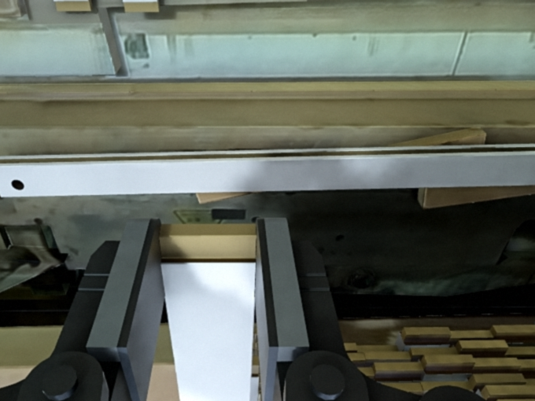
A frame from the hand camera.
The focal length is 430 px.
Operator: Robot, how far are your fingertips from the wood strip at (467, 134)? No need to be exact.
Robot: ~24 cm
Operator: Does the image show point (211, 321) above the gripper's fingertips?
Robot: no
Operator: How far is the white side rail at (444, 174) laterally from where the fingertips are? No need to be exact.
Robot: right 14 cm
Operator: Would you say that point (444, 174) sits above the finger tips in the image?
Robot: yes
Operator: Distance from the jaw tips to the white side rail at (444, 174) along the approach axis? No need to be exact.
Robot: ~16 cm
